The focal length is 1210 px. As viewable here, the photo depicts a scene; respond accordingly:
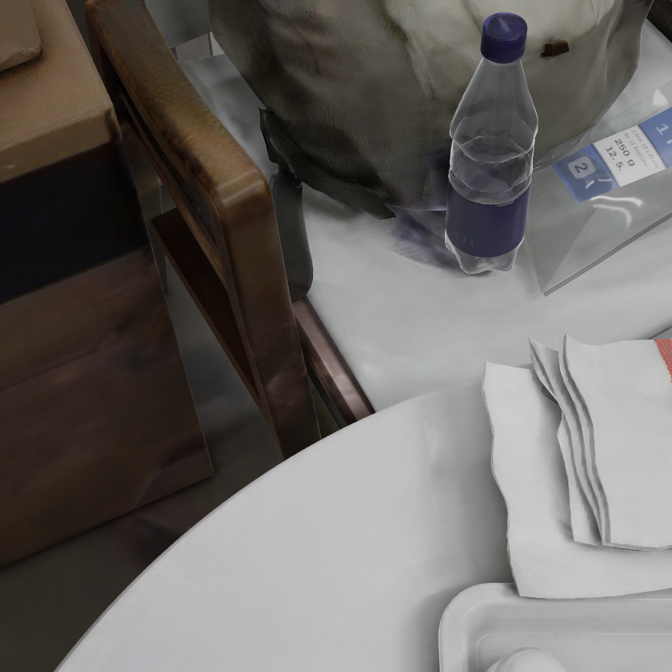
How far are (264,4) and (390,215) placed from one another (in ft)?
0.627

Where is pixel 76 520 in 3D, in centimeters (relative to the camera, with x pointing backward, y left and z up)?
(-143.4, 30.8, -21.8)

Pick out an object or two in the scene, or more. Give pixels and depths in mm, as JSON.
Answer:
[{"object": "plastic bottle", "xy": [491, 125], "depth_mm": 841}]

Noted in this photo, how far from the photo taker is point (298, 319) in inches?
36.59

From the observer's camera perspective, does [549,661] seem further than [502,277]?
No

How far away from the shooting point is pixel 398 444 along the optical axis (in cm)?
73.2

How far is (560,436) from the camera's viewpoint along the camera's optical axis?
0.672m

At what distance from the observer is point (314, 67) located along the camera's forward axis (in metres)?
0.936

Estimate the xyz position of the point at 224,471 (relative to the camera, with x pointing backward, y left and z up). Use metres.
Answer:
(-1.513, 0.139, -0.170)

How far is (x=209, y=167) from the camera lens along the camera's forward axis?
759 mm

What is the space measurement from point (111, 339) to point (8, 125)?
0.315 meters

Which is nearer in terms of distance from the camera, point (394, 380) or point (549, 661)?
point (549, 661)

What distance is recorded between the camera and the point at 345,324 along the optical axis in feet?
3.078

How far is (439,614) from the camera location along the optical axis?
688 mm

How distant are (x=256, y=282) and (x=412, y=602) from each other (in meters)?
0.244

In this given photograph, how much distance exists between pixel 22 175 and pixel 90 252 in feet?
0.423

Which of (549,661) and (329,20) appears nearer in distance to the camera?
(549,661)

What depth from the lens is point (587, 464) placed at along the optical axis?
660mm
